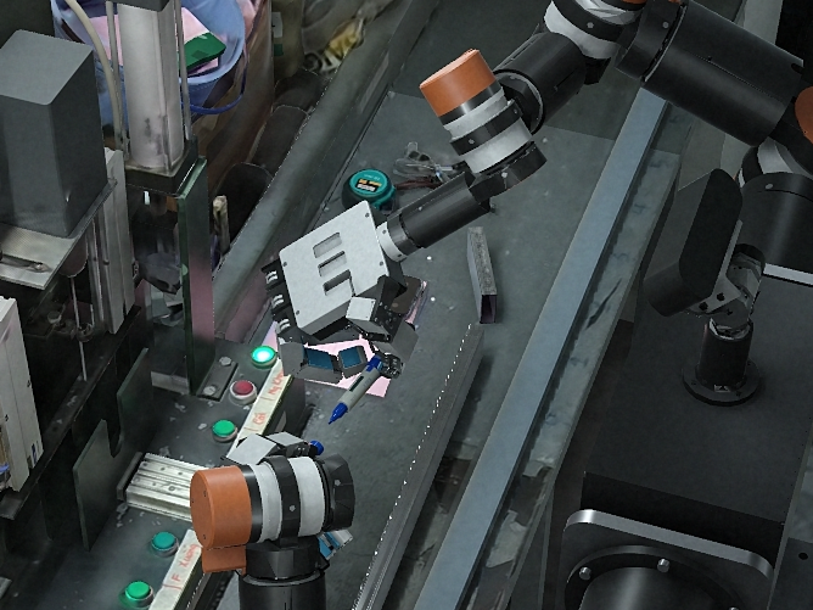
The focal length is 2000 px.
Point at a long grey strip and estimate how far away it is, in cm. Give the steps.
Position in the image: (553, 326)
Edge pixels: (506, 394), (541, 409)
Size in the image = √((541 − 506)² + (409 − 394)²) = 38 px
True size ≈ 4.5 cm
Distance = focal length × true size ÷ size in the image = 2000 × 4.5 ÷ 38 = 236.8 cm
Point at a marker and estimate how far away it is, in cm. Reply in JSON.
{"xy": [354, 397], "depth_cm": 208.7}
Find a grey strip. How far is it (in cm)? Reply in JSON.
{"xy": [438, 432], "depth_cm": 225.4}
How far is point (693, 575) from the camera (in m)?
1.73
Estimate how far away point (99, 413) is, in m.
2.12
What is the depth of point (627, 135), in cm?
269.5
